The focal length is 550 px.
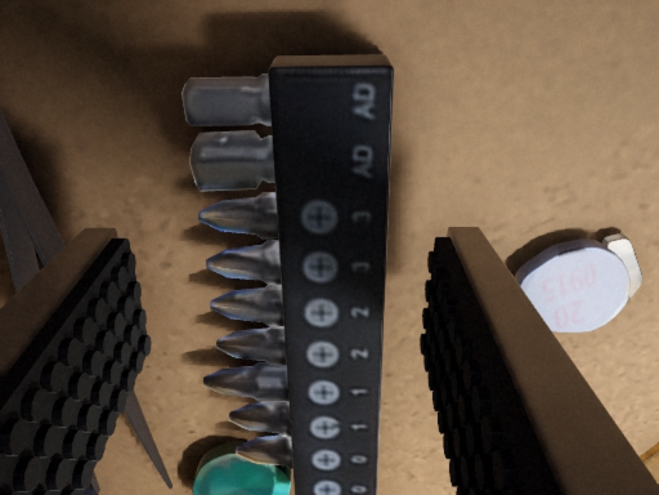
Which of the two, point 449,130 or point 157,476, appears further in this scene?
point 157,476

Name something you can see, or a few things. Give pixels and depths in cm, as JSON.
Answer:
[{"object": "labelled black bit strip", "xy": [341, 351], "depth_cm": 9.3}]

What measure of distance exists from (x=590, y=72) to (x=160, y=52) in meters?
0.064

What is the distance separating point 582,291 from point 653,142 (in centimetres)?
2.6

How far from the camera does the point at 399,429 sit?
115 millimetres

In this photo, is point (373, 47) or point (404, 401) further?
point (404, 401)

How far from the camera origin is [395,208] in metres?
0.092

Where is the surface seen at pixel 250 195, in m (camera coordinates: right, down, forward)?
(-0.013, -0.009, 0.091)

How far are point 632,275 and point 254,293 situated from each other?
0.214 ft

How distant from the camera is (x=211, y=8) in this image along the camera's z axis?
7.8 centimetres

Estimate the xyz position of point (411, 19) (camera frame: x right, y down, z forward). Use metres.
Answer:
(0.012, -0.032, 0.078)

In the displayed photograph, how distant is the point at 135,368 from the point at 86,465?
18mm

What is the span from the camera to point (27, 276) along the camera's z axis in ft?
0.305

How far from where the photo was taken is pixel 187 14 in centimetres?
7.8

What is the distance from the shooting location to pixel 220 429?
0.380 feet

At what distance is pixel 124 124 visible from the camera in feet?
0.280

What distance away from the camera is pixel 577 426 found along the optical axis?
0.147 ft
